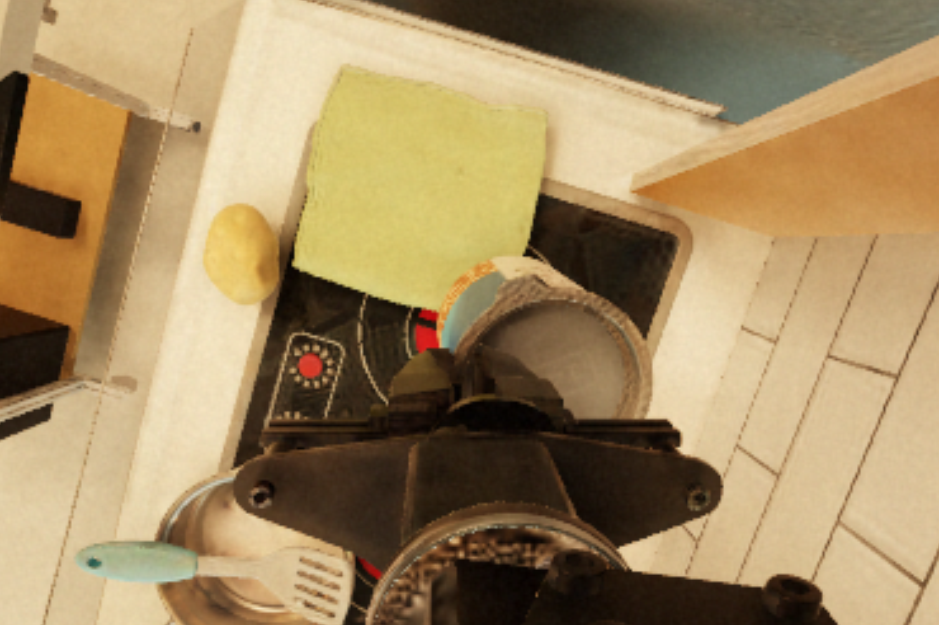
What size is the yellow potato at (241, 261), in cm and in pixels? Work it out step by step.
Actual size ~ 4.7 cm
Endpoints: (241, 203), (241, 304)
Size in the image = 304 - 203 = 101 px
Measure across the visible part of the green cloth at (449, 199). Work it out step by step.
Actual size ~ 10.9 cm
Endpoints: (307, 169), (532, 217)
Size in the image = sqrt((532 - 307)**2 + (217 - 169)**2) = 230 px
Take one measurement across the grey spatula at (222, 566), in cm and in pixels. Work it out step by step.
Actual size ~ 11.3 cm
Endpoints: (112, 541), (350, 595)
Size in the image = sqrt((350 - 112)**2 + (595 - 541)**2) = 244 px
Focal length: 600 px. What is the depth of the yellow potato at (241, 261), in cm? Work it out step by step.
Depth = focal length * actual size / size in the image = 600 * 4.7 / 101 = 27.9 cm
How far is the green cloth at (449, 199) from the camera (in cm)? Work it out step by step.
Depth = focal length * actual size / size in the image = 600 * 10.9 / 230 = 28.4 cm
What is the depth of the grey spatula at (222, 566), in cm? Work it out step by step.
Depth = focal length * actual size / size in the image = 600 * 11.3 / 244 = 27.8 cm
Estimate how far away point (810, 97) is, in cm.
14.1
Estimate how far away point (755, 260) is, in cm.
29.5
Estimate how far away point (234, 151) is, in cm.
30.3
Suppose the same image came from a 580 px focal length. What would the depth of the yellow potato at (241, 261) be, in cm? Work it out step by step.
Depth = focal length * actual size / size in the image = 580 * 4.7 / 101 = 27.0 cm
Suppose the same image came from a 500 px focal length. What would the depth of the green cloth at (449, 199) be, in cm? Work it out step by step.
Depth = focal length * actual size / size in the image = 500 * 10.9 / 230 = 23.7 cm
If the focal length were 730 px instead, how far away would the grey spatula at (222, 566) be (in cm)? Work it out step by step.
Depth = focal length * actual size / size in the image = 730 * 11.3 / 244 = 33.8 cm
